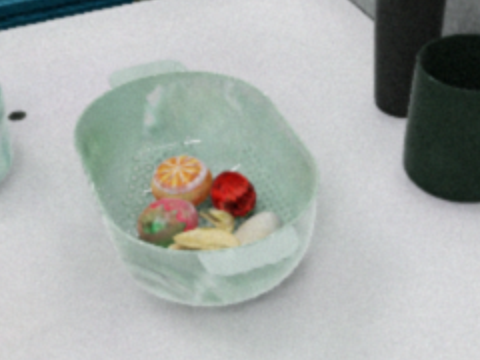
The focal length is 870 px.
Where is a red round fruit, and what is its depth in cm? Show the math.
Location: (239, 199)
Edges: (212, 182), (254, 205)
Apparent size = sqrt((254 - 212)^2 + (205 - 182)^2) = 48 px
Physical size: about 4.4 cm
Depth = focal length * physical size / apparent size = 870 * 4.4 / 48 = 79.8 cm
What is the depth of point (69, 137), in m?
0.910
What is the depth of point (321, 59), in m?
1.037
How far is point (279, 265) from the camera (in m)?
0.671
